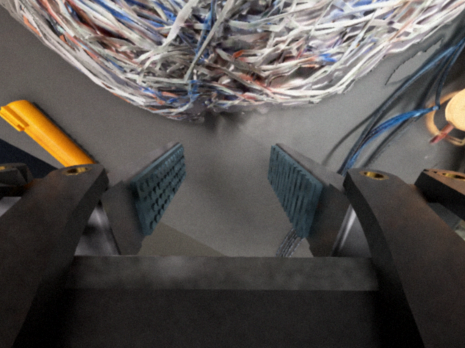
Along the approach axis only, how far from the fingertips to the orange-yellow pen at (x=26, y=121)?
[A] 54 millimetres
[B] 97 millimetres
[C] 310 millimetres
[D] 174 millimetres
A
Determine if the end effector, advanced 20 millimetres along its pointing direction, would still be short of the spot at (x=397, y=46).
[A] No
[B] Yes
B
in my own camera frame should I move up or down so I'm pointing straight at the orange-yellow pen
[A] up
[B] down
A
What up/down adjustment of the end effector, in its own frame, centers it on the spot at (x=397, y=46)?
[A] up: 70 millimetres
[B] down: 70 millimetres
A
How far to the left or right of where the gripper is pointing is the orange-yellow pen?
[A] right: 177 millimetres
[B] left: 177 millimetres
B
